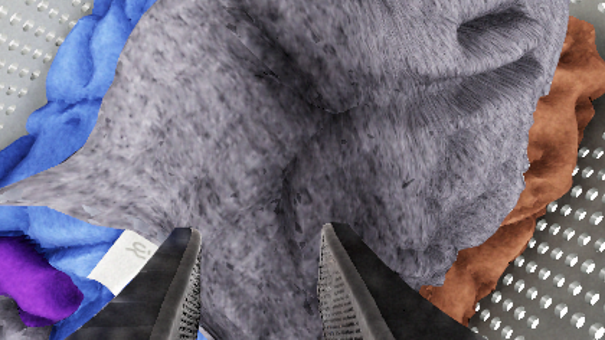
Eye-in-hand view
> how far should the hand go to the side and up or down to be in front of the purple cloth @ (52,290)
Left: 100 millimetres, down: 83 millimetres.
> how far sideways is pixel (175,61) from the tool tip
Left: 34 millimetres.
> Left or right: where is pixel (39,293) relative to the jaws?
Left.
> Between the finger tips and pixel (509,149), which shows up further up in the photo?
Pixel (509,149).
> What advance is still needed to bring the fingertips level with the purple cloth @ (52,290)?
Approx. 95 millimetres.
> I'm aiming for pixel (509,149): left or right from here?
Right.
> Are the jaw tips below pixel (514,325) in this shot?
No.
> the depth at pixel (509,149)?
Approx. 205 millimetres.
